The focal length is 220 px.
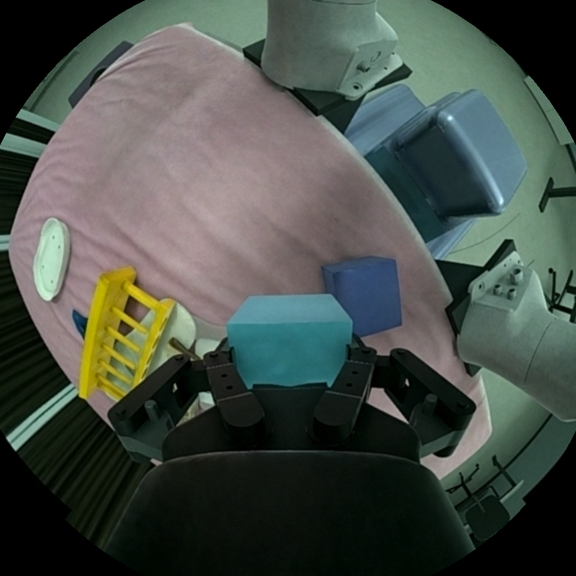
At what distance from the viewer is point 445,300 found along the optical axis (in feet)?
0.91

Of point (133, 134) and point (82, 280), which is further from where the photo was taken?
point (82, 280)

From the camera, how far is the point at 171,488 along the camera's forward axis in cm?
1.9

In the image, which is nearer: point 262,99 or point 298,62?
point 298,62

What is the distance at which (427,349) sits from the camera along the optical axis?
292mm

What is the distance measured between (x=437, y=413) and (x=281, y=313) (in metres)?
0.10

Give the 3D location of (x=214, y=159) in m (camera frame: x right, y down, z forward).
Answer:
(-0.094, -0.163, 0.237)

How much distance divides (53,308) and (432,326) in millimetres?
705

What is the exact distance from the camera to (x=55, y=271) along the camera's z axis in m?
0.25

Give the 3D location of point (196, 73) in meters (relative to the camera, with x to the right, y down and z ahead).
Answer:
(-0.141, -0.330, 0.204)

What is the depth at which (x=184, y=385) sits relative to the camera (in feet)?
0.33

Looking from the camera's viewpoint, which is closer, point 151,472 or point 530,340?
point 151,472

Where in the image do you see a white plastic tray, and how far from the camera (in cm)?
[48,263], 24.7 cm

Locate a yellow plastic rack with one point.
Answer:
(94, 356)

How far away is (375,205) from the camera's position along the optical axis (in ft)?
0.83

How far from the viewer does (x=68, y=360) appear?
0.966 ft

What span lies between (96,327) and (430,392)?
31.9 cm

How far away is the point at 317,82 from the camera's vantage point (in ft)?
0.61

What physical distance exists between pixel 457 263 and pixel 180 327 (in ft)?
1.68
